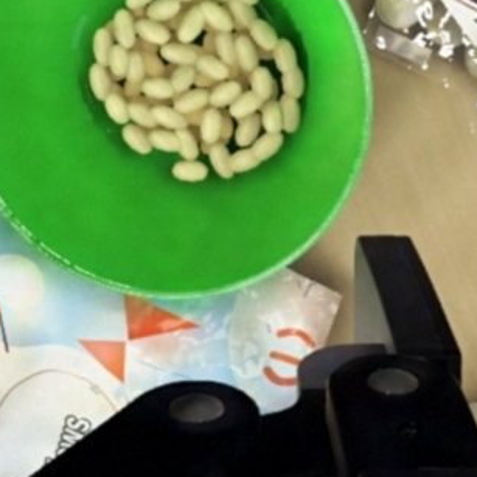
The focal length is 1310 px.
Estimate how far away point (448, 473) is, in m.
0.100
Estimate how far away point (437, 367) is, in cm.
12.5
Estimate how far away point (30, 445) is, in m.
0.531
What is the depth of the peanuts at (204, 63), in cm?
55.3
